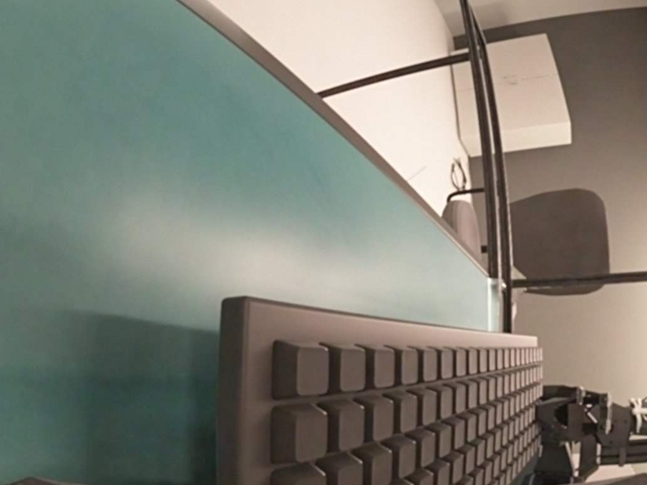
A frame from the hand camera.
The depth of pixel column 138, row 102 is 122 millimetres.
In this photo, of pixel column 58, row 136 and pixel column 186, row 386, the more distant one is pixel column 186, row 386.
Seen from the camera, pixel column 93, row 41 lies at a depth of 106 millimetres.
In this photo, of pixel column 107, row 363 and pixel column 393, row 241, the one closer to the camera is pixel column 107, row 363.
The distance from the camera to pixel column 106, row 27 is 110 millimetres.
